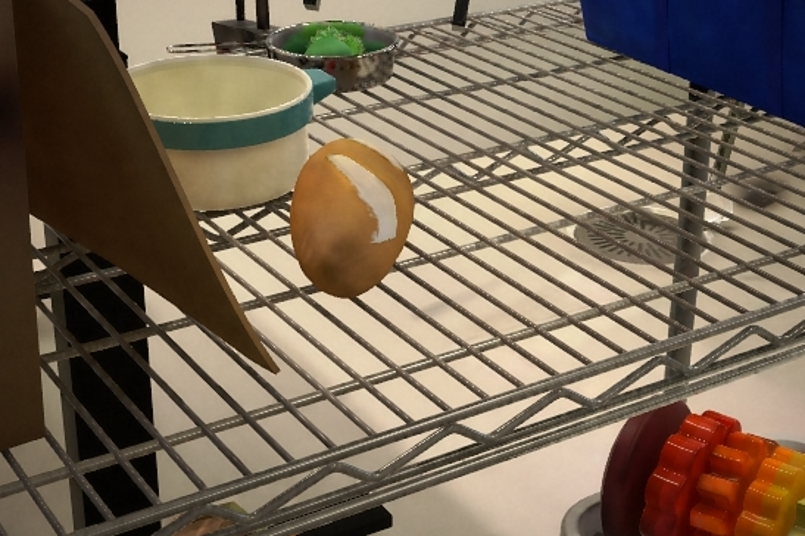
Operator: I need the width of the brown bread loaf seen at 331,192.
Robot: That'd be about 63 mm.
